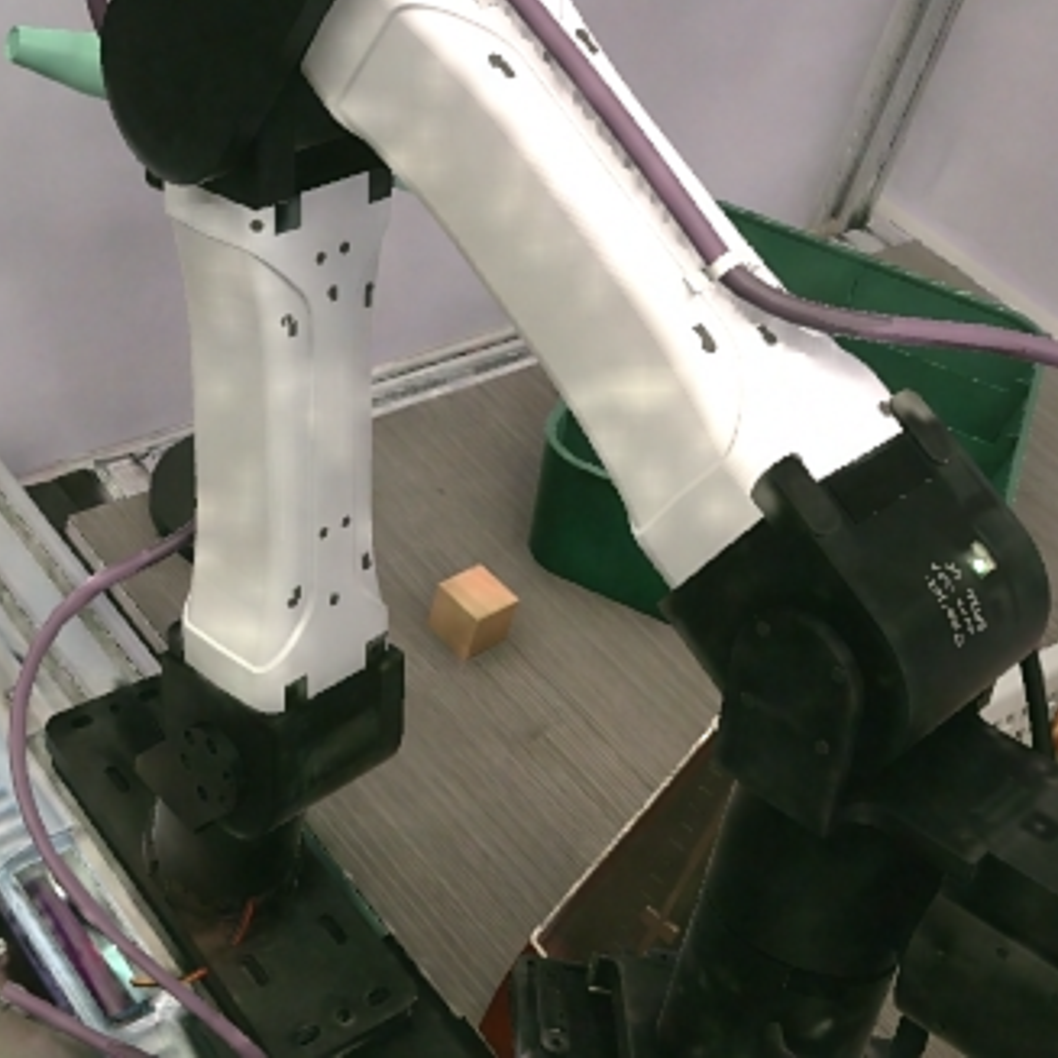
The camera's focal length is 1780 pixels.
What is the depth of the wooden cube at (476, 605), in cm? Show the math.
Real size ≈ 3.9 cm
Edges: (446, 640), (498, 582)
Size in pixels = √((498 − 446)² + (640 − 582)²) = 78 px
Distance from the camera = focal length × real size / size in pixels = 1780 × 3.9 / 78 = 89.0 cm
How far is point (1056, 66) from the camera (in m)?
1.214
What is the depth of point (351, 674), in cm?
65.3
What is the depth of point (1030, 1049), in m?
0.425
